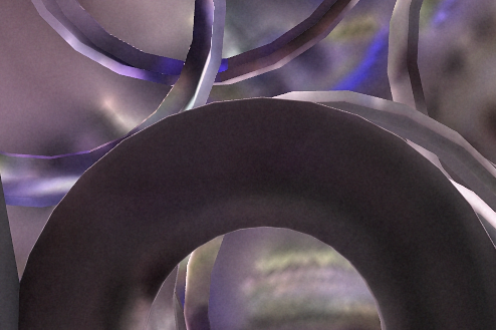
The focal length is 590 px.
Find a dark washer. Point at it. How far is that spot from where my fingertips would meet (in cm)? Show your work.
Where the fingertips would meet: at (264, 251), depth ≈ 6.5 cm
Dark washer: at (117, 202), depth ≈ 6.8 cm
Forward = object depth - fingertip depth = 6.8 - 6.5 = 0.3 cm
Right of the fingertips ≈ -1.7 cm
Down from the fingertips ≈ -0.5 cm
Straight-line distance = √(forward² + right² + down²) = √(0.3² + (-1.7)² + (-0.5)²) = 1.8 cm
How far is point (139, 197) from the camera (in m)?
0.068
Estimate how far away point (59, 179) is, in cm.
10.4
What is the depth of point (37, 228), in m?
0.120
